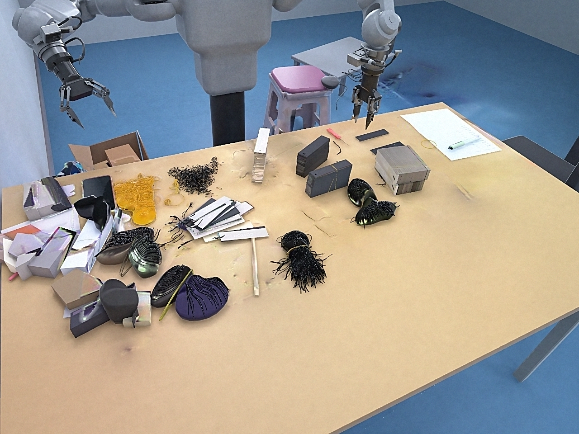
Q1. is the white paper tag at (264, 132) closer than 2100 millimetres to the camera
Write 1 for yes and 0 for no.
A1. 1

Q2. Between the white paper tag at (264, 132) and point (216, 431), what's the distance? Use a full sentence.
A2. Point (216, 431) lies at a distance from the white paper tag at (264, 132) of about 783 millimetres.

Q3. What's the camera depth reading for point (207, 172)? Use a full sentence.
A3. The estimated depth of point (207, 172) from the camera is 1218 millimetres.

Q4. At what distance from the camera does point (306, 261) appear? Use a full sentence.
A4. Relative to the camera, point (306, 261) sits at a depth of 961 millimetres.

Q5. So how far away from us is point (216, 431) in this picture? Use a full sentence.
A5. Point (216, 431) lies at roughly 701 millimetres from the camera.

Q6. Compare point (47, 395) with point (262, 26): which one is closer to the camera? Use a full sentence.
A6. In the depth comparison of point (47, 395) and point (262, 26), the closer one is point (47, 395).

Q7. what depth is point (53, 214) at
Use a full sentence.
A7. The camera's distance to point (53, 214) comes out to 1051 millimetres.

